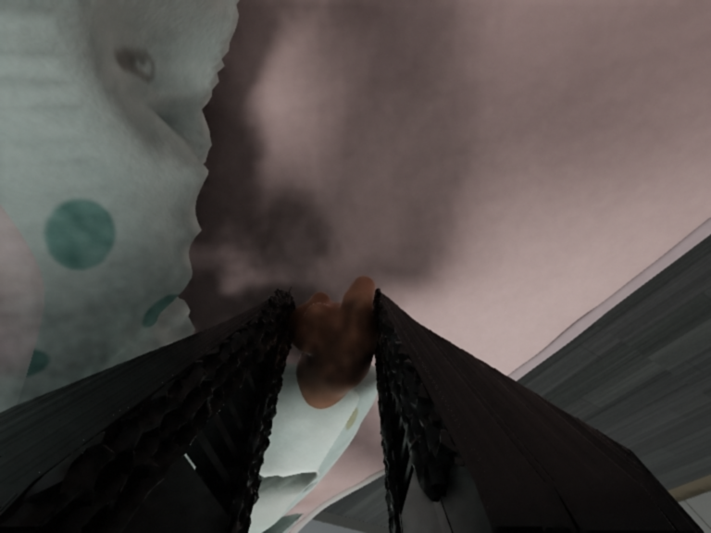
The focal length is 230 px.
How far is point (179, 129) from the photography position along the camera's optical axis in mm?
66

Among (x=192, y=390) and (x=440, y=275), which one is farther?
(x=440, y=275)

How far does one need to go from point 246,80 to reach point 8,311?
9.6 cm

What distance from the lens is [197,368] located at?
4.2 cm

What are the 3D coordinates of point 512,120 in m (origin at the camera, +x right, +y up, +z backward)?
(0.064, 0.060, -0.095)

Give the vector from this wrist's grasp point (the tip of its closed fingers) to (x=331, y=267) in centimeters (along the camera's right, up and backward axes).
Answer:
(-0.3, 1.5, -2.7)

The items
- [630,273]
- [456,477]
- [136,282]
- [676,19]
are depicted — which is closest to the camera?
[456,477]

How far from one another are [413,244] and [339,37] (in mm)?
87

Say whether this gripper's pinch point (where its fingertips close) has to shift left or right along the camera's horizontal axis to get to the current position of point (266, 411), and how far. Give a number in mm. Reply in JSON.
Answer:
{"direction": "left", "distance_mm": 18}

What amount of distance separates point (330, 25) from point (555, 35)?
3.17 inches

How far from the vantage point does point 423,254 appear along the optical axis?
121 millimetres

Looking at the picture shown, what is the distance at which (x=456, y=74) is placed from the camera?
8.8cm

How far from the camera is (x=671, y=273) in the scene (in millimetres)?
972

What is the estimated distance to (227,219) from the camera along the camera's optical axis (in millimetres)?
114

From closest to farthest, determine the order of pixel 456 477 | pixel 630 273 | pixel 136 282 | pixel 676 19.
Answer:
1. pixel 456 477
2. pixel 136 282
3. pixel 676 19
4. pixel 630 273

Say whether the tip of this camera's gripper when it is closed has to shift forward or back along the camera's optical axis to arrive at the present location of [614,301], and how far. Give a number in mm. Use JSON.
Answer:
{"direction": "forward", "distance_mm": 35}

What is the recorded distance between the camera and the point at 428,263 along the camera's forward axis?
124mm

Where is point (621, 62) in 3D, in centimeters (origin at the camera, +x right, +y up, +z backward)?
(9.9, 7.6, -8.6)

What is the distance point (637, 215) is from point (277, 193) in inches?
6.80

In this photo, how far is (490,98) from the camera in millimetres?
92

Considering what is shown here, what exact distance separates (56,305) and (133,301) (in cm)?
1.3

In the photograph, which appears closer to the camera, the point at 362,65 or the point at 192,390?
the point at 192,390

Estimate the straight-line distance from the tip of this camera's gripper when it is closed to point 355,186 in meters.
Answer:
0.054

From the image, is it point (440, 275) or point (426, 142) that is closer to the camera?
point (426, 142)

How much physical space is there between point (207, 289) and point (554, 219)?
0.608ft

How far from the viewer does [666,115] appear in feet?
0.308

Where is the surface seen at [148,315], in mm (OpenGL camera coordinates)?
(-63, -15, -71)
